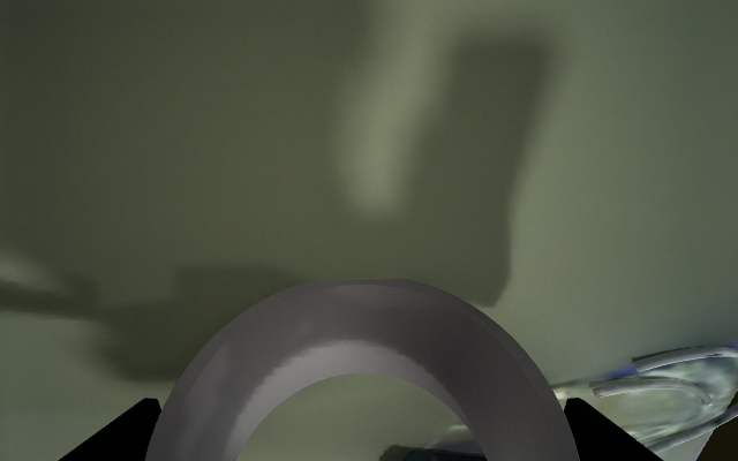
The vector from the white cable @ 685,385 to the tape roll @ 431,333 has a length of 12 centimetres.
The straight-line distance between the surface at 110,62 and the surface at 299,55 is 3 centimetres.
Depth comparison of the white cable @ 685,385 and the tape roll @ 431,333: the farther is the white cable.
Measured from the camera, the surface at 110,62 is 7 centimetres away.
